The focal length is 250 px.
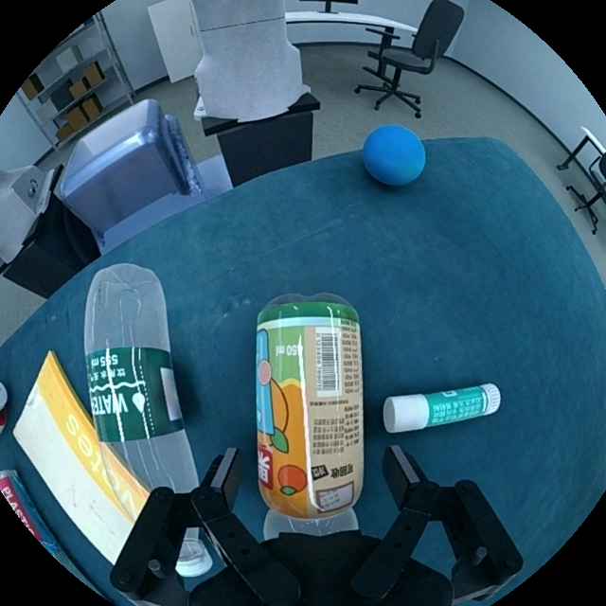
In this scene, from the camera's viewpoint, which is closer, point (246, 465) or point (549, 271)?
point (246, 465)

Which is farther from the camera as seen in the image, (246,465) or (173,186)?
(173,186)

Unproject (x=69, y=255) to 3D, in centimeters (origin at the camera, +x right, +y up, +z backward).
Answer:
(-46.1, 9.5, -32.2)

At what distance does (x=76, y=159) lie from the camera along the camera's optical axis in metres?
0.236

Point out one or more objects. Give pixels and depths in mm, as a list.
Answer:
- juice bottle (297,383): 110 mm
- clear water bottle (125,369): 112 mm
- blue ball (390,152): 179 mm

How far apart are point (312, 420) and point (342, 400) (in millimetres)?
17

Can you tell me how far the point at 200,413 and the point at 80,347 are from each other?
0.151m

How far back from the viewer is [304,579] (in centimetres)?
4.1

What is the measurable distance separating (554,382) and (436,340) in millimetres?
180

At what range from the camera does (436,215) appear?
216mm

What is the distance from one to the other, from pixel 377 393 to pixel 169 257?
0.692ft

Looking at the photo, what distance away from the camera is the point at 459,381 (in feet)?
0.541

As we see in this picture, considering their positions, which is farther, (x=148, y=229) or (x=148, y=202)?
(x=148, y=202)

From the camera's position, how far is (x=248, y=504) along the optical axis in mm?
137

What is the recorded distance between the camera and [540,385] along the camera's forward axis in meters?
0.158

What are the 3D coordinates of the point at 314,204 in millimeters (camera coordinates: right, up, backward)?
(11, 93, -217)

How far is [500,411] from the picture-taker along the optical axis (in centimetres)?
15.4

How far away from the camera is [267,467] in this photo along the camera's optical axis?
0.105 metres
